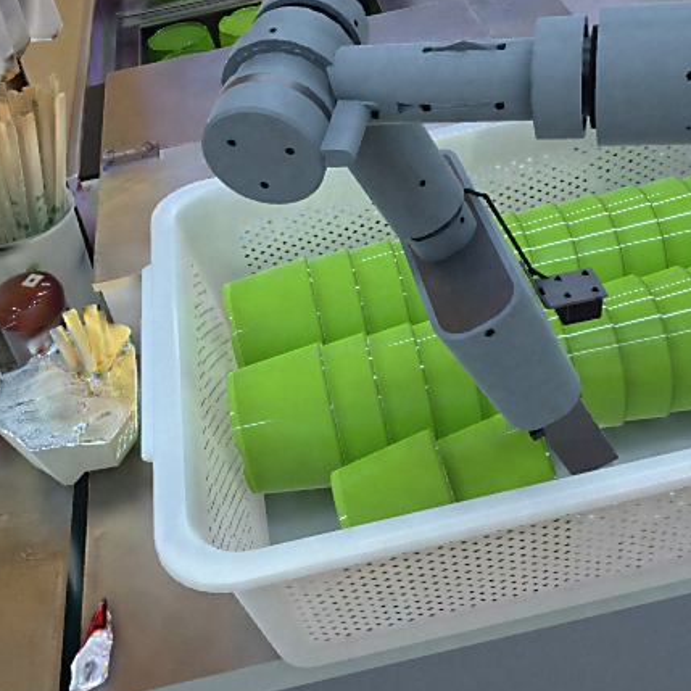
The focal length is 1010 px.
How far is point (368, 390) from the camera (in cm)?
70.6
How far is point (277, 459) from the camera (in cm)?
71.2
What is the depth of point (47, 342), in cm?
89.2
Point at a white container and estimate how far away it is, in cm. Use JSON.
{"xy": [68, 390], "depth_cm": 82.5}
